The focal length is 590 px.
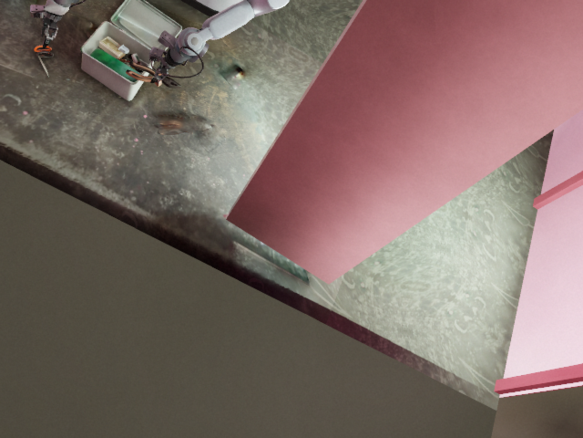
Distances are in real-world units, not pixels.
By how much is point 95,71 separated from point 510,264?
78.02 inches

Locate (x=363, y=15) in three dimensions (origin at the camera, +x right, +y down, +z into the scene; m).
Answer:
(0.149, -0.423, 1.225)

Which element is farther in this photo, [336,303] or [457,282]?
[457,282]

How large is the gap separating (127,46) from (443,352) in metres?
1.81

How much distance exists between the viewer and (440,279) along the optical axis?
2535mm

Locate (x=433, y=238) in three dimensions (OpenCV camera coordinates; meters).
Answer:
(0.628, 0.087, 2.601)

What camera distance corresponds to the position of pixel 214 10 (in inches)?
100.21

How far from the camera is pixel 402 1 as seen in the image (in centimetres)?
115.5

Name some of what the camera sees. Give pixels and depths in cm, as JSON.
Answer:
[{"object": "pale plastic tub", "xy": [127, 89], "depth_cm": 232.8}]

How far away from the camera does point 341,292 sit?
2360mm

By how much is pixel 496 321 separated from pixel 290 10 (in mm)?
1719

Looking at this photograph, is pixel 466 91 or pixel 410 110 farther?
pixel 410 110

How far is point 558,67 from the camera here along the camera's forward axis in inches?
43.85

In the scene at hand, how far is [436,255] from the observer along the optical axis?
8.445 ft

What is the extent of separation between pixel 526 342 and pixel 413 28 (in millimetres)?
1693

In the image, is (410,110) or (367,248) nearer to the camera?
(410,110)

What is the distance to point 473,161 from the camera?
4.641 ft

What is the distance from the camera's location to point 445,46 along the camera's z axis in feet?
3.91
